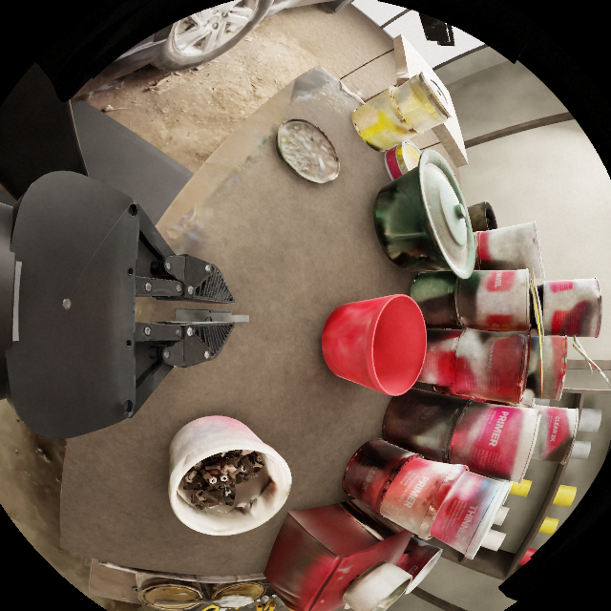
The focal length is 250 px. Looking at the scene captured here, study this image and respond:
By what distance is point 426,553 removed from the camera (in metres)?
0.234

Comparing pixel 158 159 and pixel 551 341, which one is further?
pixel 158 159

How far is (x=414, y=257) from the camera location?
339mm

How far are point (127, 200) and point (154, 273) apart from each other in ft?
0.167

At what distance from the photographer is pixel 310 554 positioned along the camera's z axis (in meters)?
0.192

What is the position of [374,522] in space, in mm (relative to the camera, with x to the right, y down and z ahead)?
(98, 307, 252)

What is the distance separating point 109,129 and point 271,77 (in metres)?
1.094

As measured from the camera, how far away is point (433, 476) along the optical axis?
225mm

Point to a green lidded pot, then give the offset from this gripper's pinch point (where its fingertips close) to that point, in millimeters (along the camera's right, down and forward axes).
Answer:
[399, 241], offset (204, -104, 140)

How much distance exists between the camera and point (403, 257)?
353 mm

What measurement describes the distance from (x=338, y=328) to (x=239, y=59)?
1605 mm

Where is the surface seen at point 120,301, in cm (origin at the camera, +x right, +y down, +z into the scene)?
(-6.0, -0.1, 6.6)

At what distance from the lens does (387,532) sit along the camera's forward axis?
22.7 centimetres

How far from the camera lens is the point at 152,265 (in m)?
0.108

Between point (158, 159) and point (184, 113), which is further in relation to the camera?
point (184, 113)

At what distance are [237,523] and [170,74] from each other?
4.946 ft

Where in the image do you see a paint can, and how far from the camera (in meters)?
(389, 458), 0.287 meters

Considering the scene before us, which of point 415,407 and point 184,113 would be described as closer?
point 415,407

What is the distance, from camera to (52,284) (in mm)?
40
